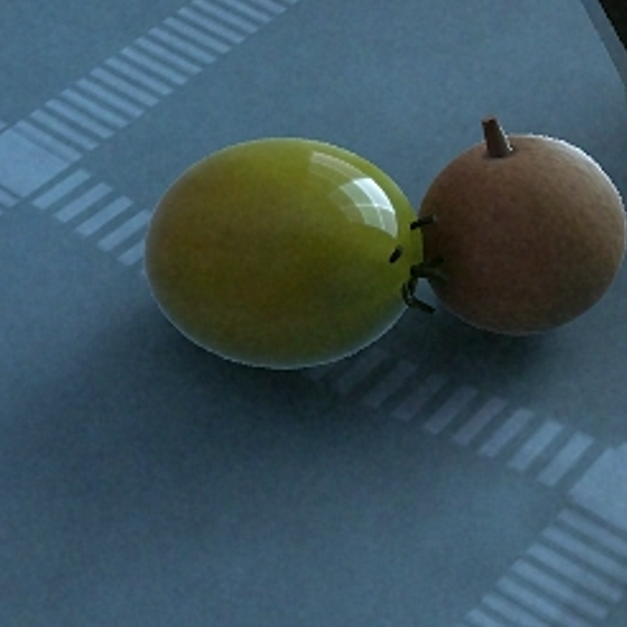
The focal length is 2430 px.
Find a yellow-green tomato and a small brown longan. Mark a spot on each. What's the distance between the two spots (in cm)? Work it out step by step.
Yellow-green tomato: at (302, 294), depth ≈ 29.7 cm
Small brown longan: at (516, 266), depth ≈ 30.2 cm
Offset across the image ≈ 2.7 cm
Depth offset = 30.2 − 29.7 = 0.5 cm
Straight-line distance = √(offset across the image² + depth offset²) = √(2.7² + 0.5²) = 2.7 cm
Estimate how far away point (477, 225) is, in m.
0.30
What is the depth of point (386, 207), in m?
0.30
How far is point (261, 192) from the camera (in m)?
0.30
